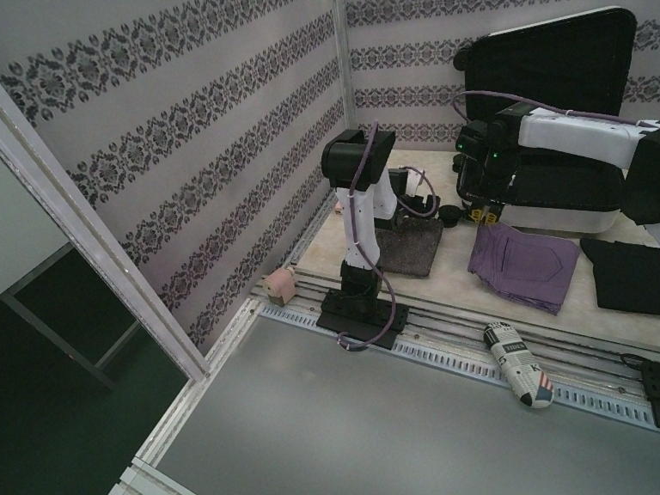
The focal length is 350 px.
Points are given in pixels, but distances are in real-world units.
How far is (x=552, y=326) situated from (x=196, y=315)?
0.763m

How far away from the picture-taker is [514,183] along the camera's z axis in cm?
108.4

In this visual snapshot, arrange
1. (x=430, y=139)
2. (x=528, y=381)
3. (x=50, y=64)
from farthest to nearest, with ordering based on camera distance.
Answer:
(x=430, y=139) > (x=528, y=381) > (x=50, y=64)

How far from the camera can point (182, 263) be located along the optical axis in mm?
699

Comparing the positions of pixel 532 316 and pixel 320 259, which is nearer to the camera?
pixel 532 316

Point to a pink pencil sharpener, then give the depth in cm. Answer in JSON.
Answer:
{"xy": [277, 290], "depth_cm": 83.5}

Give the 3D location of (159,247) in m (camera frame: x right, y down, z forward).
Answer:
(-0.326, 0.001, 0.639)

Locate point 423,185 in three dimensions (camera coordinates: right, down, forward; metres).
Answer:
(0.308, -0.210, 1.187)

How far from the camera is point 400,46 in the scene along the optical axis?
3.775ft

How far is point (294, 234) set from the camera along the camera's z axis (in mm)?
1122

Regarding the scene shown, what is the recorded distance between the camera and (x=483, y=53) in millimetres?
1009

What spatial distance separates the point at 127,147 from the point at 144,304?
267mm

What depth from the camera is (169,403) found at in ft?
5.142

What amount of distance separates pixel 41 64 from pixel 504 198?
32.41 inches

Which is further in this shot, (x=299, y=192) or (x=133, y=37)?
(x=299, y=192)

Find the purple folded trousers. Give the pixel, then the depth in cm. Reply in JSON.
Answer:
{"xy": [537, 281], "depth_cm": 82.3}

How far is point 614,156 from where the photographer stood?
541 millimetres

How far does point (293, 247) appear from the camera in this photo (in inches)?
44.49

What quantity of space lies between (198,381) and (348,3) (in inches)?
46.99

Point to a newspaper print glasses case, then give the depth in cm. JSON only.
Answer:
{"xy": [528, 379], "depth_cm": 63.4}
